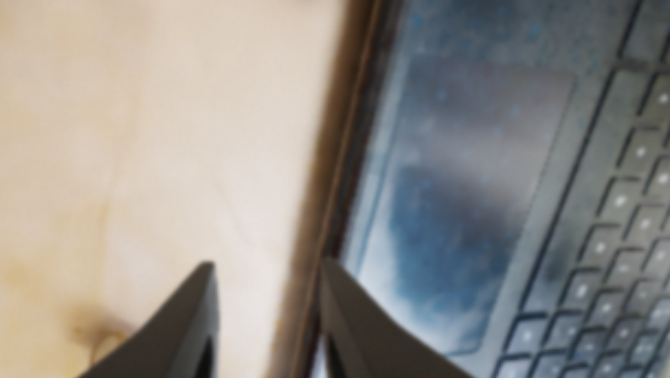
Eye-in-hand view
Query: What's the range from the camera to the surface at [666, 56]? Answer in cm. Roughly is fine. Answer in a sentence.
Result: The camera's distance to the surface at [666, 56] comes out to 20 centimetres.
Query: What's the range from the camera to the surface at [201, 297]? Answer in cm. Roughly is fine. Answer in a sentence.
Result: The camera's distance to the surface at [201, 297] comes out to 9 centimetres.
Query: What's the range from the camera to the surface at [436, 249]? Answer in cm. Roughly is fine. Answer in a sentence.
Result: The camera's distance to the surface at [436, 249] comes out to 19 centimetres.
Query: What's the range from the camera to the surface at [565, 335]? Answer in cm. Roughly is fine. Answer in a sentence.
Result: The camera's distance to the surface at [565, 335] comes out to 24 centimetres.
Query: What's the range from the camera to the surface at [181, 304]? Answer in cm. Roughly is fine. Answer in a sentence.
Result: The camera's distance to the surface at [181, 304] comes out to 9 centimetres.
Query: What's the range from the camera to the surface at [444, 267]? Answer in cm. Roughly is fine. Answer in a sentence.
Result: The camera's distance to the surface at [444, 267] comes out to 19 centimetres.
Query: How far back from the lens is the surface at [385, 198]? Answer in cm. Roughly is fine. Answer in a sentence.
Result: Looking through the camera, the surface at [385, 198] is about 17 centimetres away.
